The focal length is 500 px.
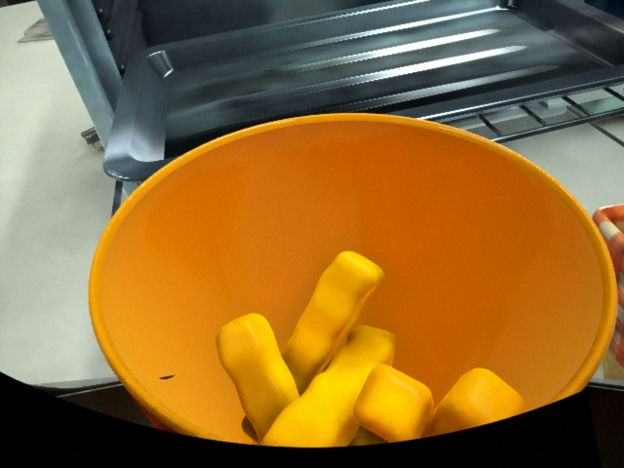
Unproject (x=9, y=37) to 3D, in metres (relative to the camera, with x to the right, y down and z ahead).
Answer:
(-0.418, -0.272, 0.690)

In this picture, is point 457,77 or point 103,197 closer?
point 457,77

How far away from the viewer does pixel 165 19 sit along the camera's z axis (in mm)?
386

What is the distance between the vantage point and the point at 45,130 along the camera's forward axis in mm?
451

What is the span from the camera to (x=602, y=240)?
0.074m

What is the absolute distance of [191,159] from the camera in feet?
0.324

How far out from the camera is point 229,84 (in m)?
0.241

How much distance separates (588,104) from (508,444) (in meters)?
0.381

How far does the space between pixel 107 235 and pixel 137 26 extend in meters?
0.311

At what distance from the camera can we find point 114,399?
72mm

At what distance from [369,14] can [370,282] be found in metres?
0.201

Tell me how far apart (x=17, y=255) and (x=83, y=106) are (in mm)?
216

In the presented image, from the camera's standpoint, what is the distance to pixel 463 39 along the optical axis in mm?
249

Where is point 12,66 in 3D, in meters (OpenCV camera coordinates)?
(-0.357, -0.199, 0.594)

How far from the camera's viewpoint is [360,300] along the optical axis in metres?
0.117

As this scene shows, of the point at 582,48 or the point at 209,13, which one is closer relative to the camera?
the point at 582,48

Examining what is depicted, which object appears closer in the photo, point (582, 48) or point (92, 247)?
point (582, 48)

